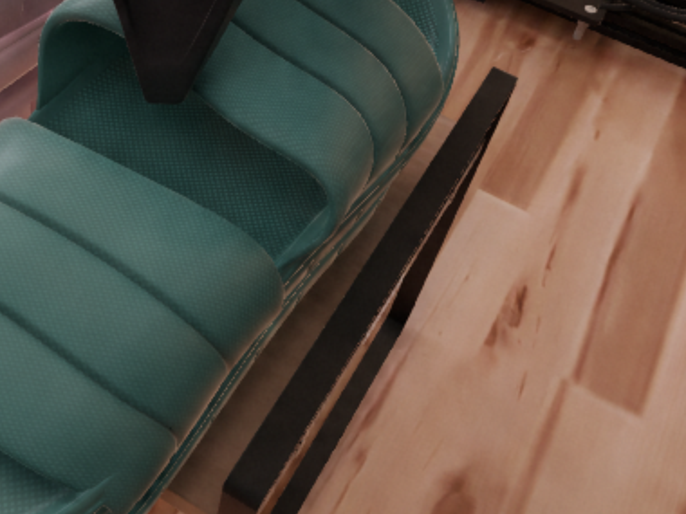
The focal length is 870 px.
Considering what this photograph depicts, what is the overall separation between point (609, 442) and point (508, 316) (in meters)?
0.08

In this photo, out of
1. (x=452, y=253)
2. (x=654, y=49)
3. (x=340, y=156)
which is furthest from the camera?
(x=654, y=49)

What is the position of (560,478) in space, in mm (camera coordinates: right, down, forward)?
(106, 109, 444)

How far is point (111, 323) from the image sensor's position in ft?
0.70

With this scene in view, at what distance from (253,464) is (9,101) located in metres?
0.16

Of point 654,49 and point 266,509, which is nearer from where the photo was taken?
point 266,509

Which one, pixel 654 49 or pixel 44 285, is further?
pixel 654 49

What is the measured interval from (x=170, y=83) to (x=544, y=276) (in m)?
0.34

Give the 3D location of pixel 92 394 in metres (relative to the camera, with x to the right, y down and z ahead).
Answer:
(-0.061, 0.033, 0.209)

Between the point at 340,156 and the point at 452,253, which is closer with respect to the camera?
the point at 340,156

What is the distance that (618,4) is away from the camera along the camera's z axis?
0.65 metres

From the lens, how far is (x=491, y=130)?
36.2 centimetres

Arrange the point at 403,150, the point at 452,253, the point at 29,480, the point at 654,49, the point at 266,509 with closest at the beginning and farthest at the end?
the point at 29,480 → the point at 403,150 → the point at 266,509 → the point at 452,253 → the point at 654,49

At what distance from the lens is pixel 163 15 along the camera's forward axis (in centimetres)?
21.4

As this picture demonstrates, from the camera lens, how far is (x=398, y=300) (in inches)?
18.36

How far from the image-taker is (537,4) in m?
0.68

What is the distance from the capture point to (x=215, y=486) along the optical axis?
254 mm

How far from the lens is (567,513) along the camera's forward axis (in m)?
0.43

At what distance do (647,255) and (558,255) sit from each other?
57 mm

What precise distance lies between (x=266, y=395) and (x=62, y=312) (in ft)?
0.27

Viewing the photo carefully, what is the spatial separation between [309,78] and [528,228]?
0.33 m

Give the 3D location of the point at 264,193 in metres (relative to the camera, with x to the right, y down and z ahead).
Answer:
(-0.025, -0.020, 0.270)

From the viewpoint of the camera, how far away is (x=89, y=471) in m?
0.21
